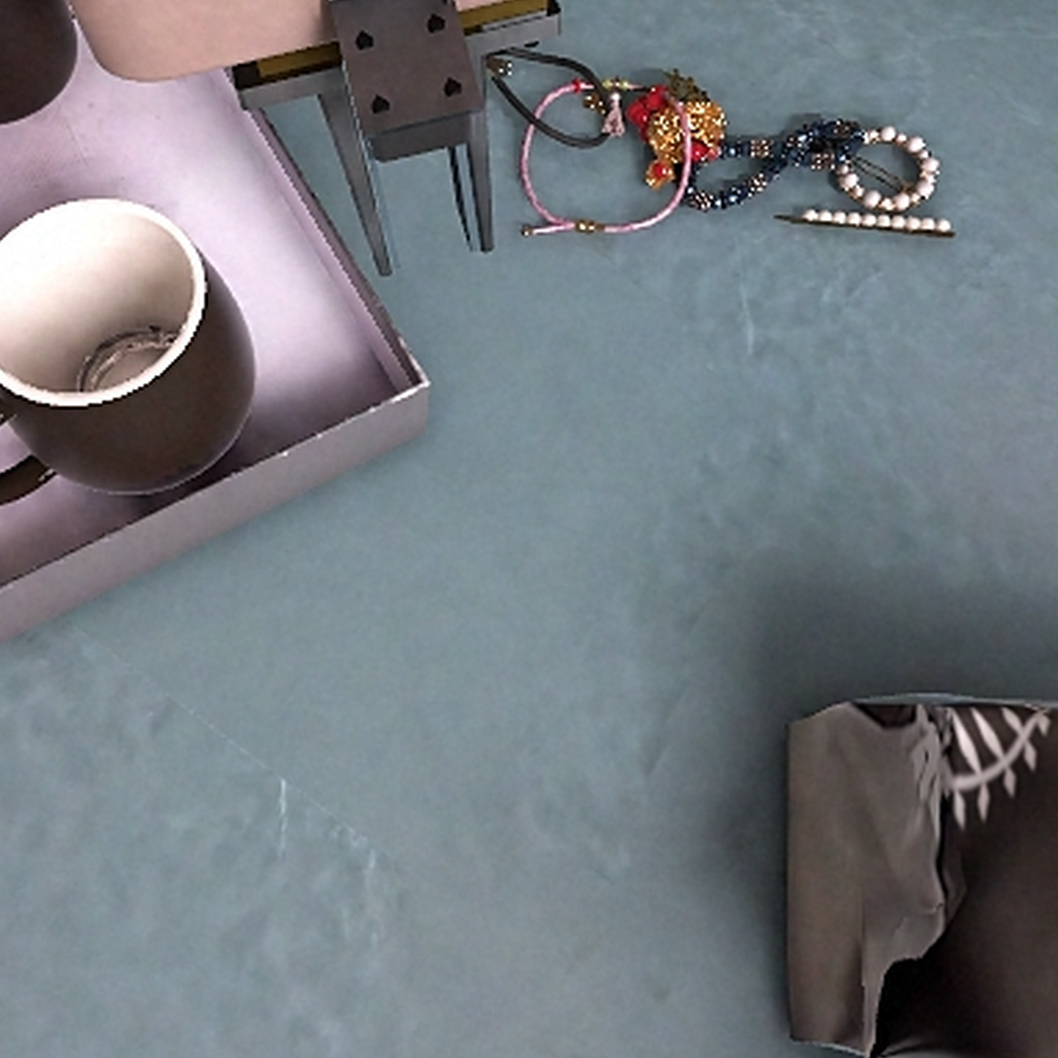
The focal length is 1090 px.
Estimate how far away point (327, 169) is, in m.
0.44
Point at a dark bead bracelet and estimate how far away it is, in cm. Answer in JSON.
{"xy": [785, 150], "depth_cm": 42.5}
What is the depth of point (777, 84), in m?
0.45
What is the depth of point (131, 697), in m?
0.36
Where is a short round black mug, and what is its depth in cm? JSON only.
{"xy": [178, 407], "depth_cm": 33.2}
